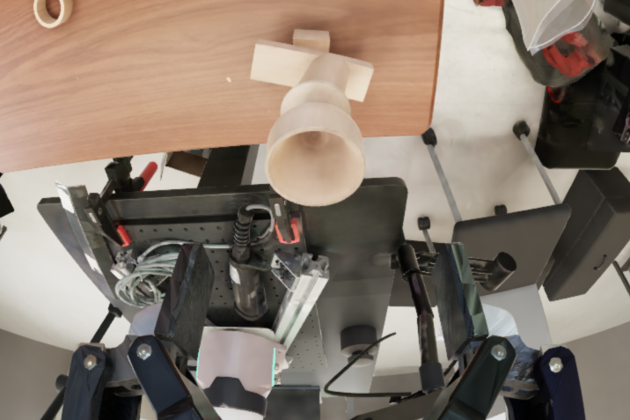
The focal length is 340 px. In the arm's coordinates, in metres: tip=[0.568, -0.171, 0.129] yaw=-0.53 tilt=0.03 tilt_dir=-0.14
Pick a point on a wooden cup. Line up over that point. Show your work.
Wooden cup: pixel (318, 125)
Going straight down, the gripper lands at: (321, 140)
Error right in the image ≈ -0.001 m
Error up in the image ≈ 0.026 m
Image right, in the arm's axes = (cos(yaw), sin(yaw)) = (cos(-0.53), sin(-0.53)) = (0.863, -0.506)
Image up, in the arm's axes = (-sin(yaw), cos(yaw)) = (0.506, 0.863)
Move = error right × image right + error up × image up = -0.001 × (0.863, -0.506) + 0.026 × (0.506, 0.863) = (0.012, 0.023) m
New position = tip + move = (0.568, -0.171) + (0.012, 0.023) = (0.580, -0.148) m
Distance to move = √(0.012² + 0.023²) = 0.026 m
Already lined up (within 0.02 m)? 0.026 ≥ 0.02, so no
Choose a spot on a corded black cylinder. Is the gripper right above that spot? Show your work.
Corded black cylinder: pixel (252, 305)
Going straight down, the gripper lands at: (321, 140)
Error right in the image ≈ -0.114 m
Error up in the image ≈ -0.379 m
Image right, in the arm's axes = (cos(yaw), sin(yaw)) = (cos(-0.53), sin(-0.53)) = (0.863, -0.506)
Image up, in the arm's axes = (-sin(yaw), cos(yaw)) = (0.506, 0.863)
Move = error right × image right + error up × image up = -0.114 × (0.863, -0.506) + (-0.379) × (0.506, 0.863) = (-0.290, -0.269) m
New position = tip + move = (0.568, -0.171) + (-0.290, -0.269) = (0.278, -0.440) m
Distance to move = √((-0.290)² + (-0.269)²) = 0.396 m
Lined up (within 0.02 m)? 0.396 ≥ 0.02, so no
